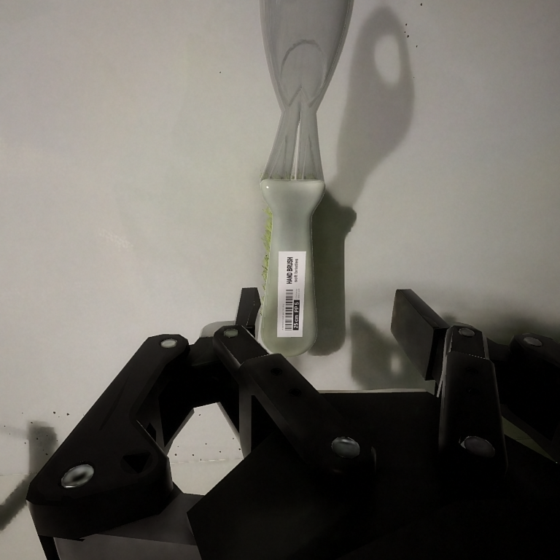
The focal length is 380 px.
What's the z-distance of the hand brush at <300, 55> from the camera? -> 6 inches, roughly.
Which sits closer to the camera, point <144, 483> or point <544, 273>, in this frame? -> Going with point <144, 483>.
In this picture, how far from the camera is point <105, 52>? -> 9 inches from the camera.
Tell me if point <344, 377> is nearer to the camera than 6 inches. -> nope
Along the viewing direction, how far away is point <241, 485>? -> It's about 3 inches away.
